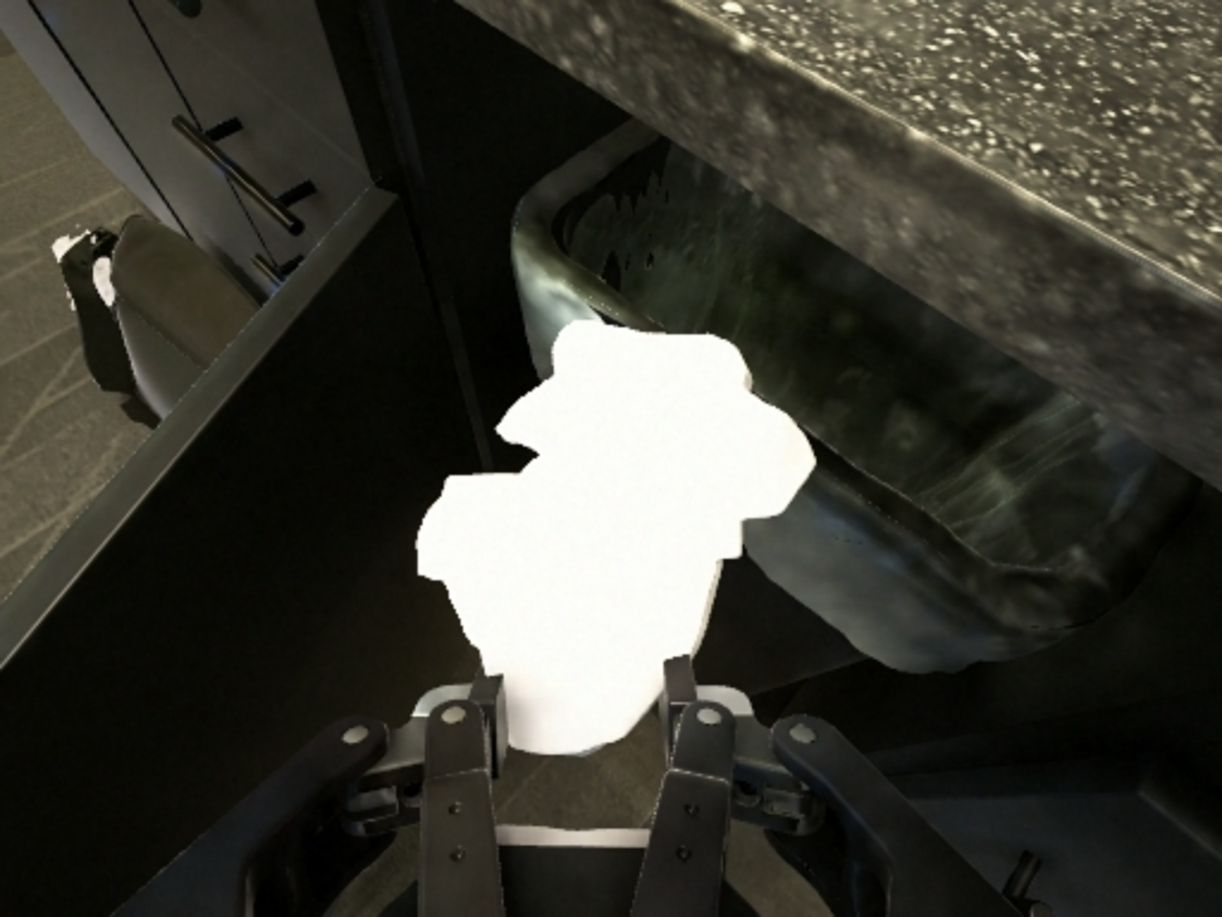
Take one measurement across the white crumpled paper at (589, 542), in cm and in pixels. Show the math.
Real span ≈ 10.1 cm
Edges: (487, 675), (737, 351)
Span in pixels = √((737 − 487)² + (675 − 351)²) = 409 px
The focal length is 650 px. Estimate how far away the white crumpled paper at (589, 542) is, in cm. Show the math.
Depth = focal length × real span ÷ span in pixels = 650 × 10.1 ÷ 409 = 16.1 cm
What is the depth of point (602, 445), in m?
0.16
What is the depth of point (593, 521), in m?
0.17
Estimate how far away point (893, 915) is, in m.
0.09
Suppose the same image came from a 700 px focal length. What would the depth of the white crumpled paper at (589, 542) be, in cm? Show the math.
Depth = focal length × real span ÷ span in pixels = 700 × 10.1 ÷ 409 = 17.3 cm
